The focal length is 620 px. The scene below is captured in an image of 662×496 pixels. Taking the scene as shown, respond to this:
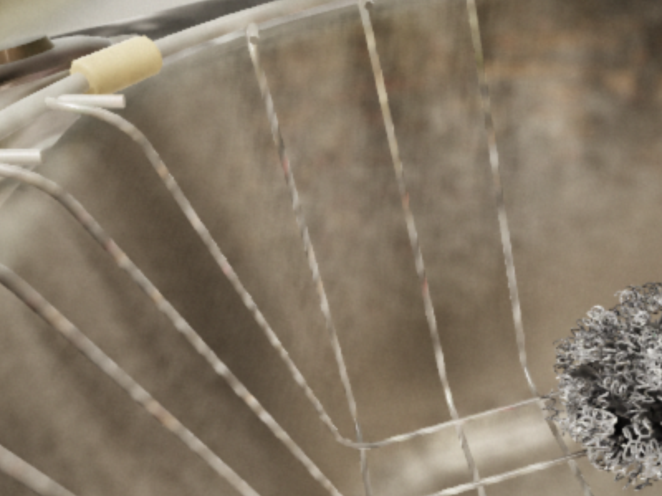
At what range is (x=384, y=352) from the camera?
0.738 ft

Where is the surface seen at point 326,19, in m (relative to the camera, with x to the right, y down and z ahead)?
(0.000, -0.062, 0.176)

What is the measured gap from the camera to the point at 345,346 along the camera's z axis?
21.6cm

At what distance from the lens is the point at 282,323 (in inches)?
7.65

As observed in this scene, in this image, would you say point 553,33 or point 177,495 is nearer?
point 177,495

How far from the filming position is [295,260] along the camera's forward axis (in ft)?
0.64

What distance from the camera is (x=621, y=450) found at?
0.453 ft

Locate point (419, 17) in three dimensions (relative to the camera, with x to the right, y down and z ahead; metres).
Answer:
(0.026, -0.064, 0.176)

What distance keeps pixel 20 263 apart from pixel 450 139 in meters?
0.14

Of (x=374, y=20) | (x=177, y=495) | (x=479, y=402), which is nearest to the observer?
(x=177, y=495)

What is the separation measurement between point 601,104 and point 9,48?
0.17m

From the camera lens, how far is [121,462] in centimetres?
9.7

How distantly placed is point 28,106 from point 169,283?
0.148ft

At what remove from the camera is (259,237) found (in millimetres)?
184

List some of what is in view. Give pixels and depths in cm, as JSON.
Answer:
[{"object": "wire drainer basket", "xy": [101, 71], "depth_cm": 12.8}]

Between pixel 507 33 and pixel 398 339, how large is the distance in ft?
0.36

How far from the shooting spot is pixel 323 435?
8.47 inches
